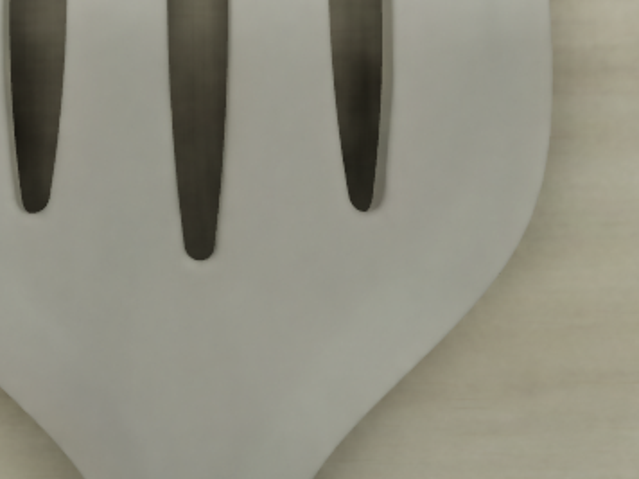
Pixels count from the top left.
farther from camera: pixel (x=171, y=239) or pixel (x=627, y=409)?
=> pixel (x=627, y=409)
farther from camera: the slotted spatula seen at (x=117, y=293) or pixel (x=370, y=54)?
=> pixel (x=370, y=54)
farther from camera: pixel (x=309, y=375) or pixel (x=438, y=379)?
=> pixel (x=438, y=379)
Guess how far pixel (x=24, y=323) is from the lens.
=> about 0.07 m
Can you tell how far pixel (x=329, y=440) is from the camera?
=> about 0.08 m
